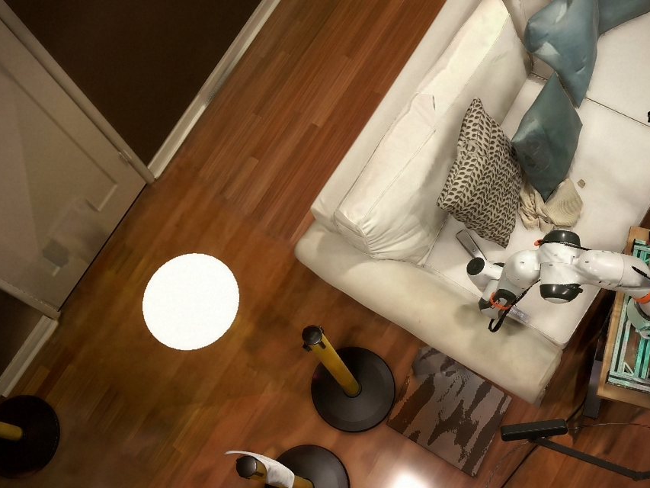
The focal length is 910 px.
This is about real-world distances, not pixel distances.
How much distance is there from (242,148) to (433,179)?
4.129 feet

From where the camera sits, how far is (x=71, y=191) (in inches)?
150.23

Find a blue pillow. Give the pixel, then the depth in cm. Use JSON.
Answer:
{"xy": [570, 47], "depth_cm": 343.3}

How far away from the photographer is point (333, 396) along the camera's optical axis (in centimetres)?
384.2

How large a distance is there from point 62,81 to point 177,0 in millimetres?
695

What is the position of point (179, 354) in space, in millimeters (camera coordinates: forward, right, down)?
(4051, -647, 493)

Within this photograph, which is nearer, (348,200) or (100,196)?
(348,200)

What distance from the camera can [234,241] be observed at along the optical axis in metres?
4.18

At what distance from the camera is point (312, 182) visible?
13.839 feet

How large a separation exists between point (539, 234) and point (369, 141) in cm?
74.4

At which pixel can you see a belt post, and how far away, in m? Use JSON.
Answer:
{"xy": [317, 464], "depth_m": 3.763}

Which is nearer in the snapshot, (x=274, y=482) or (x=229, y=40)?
(x=274, y=482)

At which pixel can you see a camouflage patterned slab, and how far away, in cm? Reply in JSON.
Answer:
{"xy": [437, 393], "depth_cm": 378.1}

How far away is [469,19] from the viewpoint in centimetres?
339.3

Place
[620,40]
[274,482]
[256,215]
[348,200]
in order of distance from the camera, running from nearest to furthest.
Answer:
[274,482]
[348,200]
[620,40]
[256,215]

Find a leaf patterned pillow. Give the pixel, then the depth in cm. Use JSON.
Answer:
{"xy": [490, 163], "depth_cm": 323.2}

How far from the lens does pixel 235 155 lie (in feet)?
14.19

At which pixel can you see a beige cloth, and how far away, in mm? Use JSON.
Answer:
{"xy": [559, 201], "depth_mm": 3445}

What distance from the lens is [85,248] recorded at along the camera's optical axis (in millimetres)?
4129

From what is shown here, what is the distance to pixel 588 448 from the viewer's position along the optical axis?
3648 mm

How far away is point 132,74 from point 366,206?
4.181 ft

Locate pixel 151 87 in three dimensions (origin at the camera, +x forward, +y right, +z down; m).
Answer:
(3.982, -0.760, -0.685)
